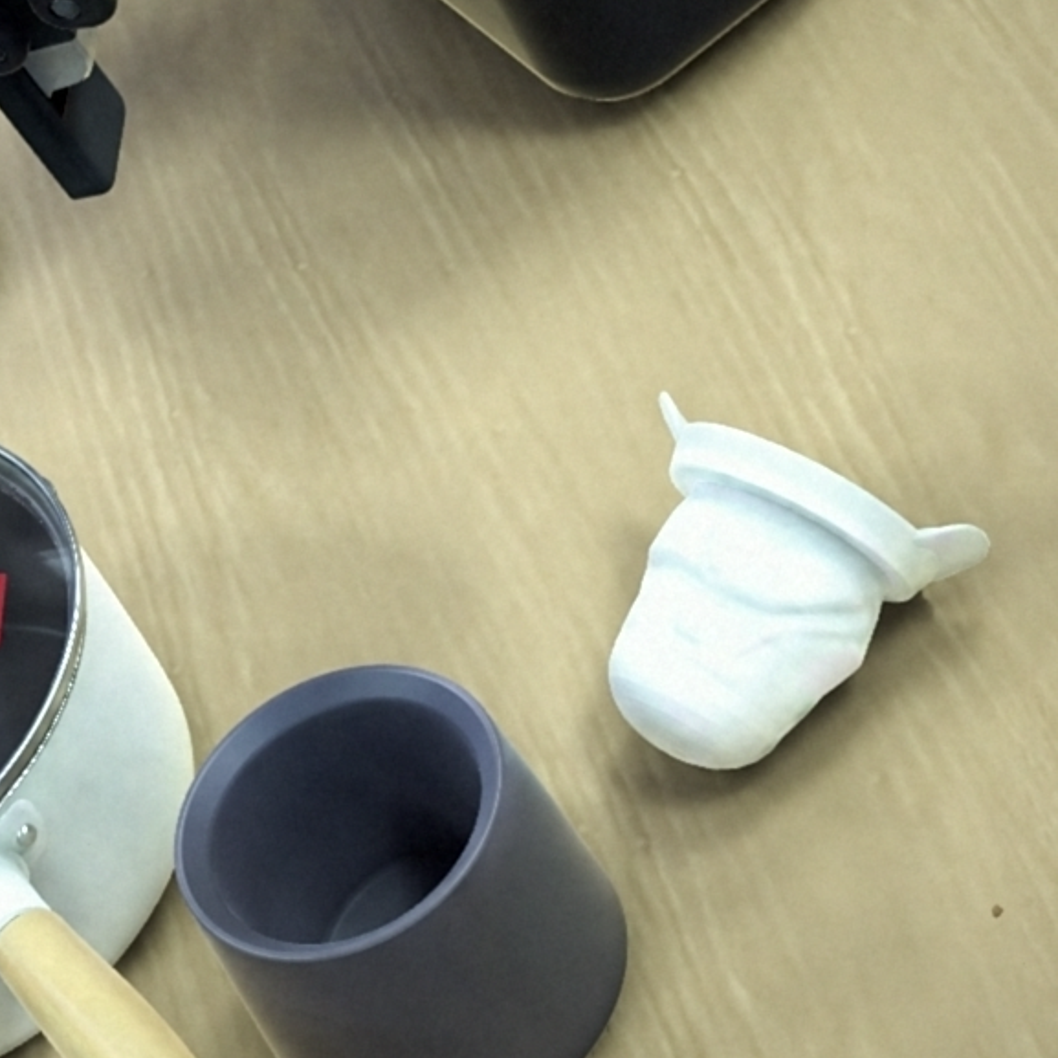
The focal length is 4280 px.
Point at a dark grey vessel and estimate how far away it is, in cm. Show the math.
Location: (345, 901)
Opposite edges: (245, 1006), (553, 801)
Size in the image = √((553 - 245)² + (1006 - 801)²) = 370 px
Actual size ≈ 9.0 cm
Distance from the camera = focal length · actual size / size in the image = 4280 · 9.0 / 370 = 104.1 cm
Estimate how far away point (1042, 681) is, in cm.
107.0
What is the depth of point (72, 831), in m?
1.101
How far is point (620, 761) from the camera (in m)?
1.110
